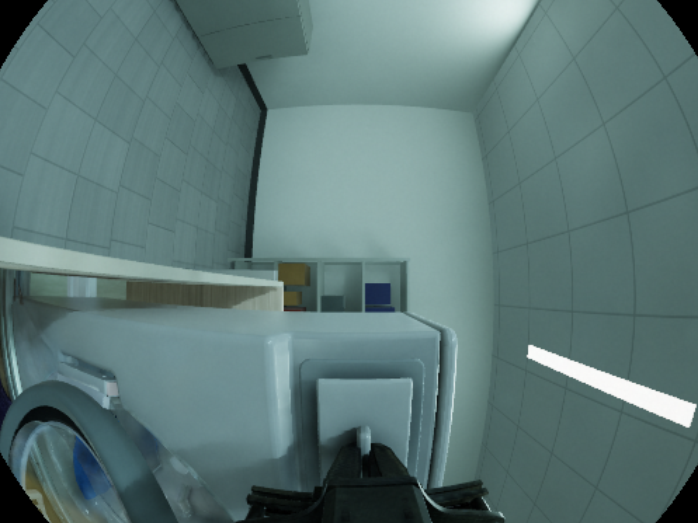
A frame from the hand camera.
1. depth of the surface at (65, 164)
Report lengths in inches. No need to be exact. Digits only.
28
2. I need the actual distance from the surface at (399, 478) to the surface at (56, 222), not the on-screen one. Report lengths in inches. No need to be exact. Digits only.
57
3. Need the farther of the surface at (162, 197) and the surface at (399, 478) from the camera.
surface at (162, 197)
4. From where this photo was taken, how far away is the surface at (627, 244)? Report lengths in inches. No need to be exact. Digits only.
41
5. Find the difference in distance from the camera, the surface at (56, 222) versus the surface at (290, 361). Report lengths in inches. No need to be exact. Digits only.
22
